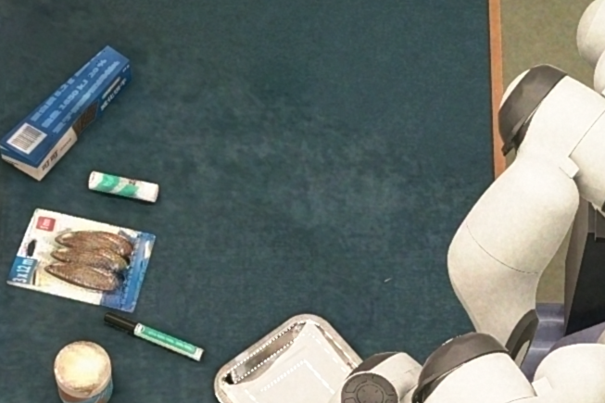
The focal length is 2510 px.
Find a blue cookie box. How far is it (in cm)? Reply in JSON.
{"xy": [81, 96], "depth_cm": 351.4}
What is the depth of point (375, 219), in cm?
349.5
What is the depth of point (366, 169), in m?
3.531
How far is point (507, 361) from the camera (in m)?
2.752
